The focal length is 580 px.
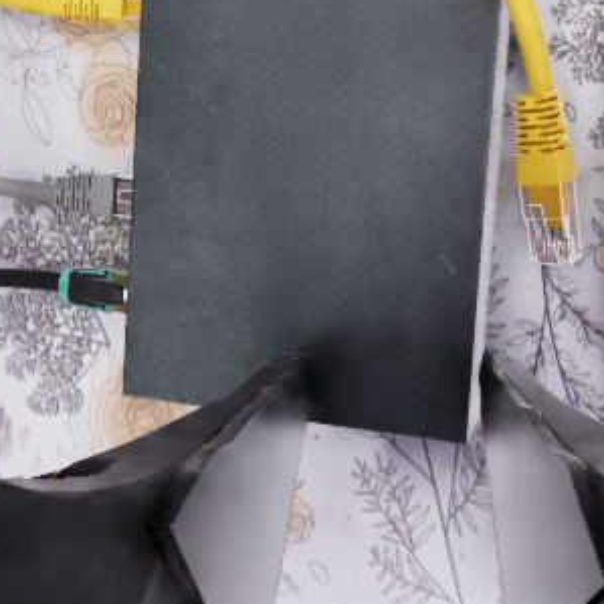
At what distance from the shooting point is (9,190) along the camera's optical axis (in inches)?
8.18

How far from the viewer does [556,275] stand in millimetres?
152

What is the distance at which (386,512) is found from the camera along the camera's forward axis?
0.18 metres

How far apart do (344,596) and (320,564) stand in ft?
0.04

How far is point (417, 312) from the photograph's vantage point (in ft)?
0.47

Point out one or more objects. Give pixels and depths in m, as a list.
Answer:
- black cable plug (108, 293): 0.185 m
- yellow plug (536, 140): 0.133 m

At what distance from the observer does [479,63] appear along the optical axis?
13.3 centimetres

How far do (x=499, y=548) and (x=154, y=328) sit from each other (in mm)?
109

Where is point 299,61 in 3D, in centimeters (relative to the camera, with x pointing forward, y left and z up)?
(15.2, -0.1, 6.3)

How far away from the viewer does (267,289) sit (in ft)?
0.53

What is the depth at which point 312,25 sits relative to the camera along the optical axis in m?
0.15

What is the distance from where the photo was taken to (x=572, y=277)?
15.0cm

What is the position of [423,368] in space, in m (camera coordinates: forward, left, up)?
(0.144, -0.032, -0.016)

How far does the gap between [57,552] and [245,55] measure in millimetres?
136

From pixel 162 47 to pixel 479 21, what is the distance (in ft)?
0.28
